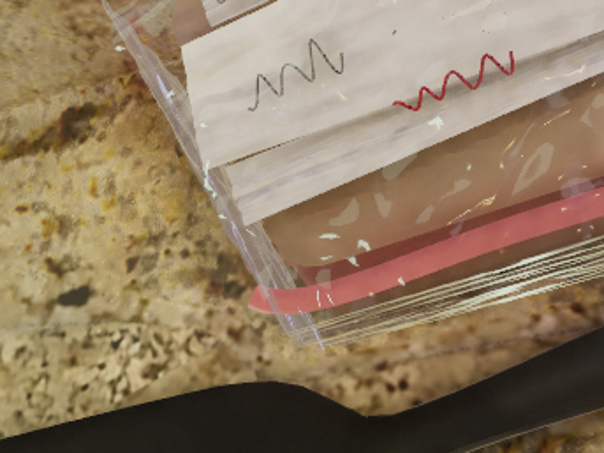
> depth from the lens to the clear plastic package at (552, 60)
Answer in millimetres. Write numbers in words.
two hundred eighty-two millimetres
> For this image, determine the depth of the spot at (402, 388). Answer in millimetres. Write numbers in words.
three hundred thirty-seven millimetres
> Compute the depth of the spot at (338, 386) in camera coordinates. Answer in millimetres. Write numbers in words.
three hundred forty-six millimetres
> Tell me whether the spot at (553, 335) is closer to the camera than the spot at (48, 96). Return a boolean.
true
